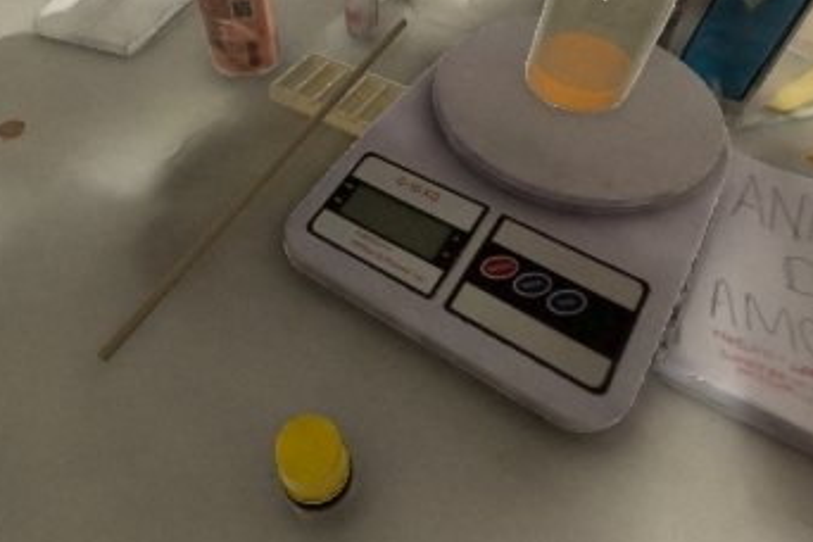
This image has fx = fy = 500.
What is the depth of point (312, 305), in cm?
23.5
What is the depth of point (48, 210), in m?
0.270
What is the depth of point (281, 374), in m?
0.215
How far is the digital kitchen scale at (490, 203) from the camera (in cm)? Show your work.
Physical size ≈ 16.6 cm
Edges: (390, 105), (684, 281)
Apparent size = sqrt((684 - 390)^2 + (281 - 105)^2) = 343 px
Depth = focal length * physical size / apparent size = 500 * 16.6 / 343 = 24.2 cm
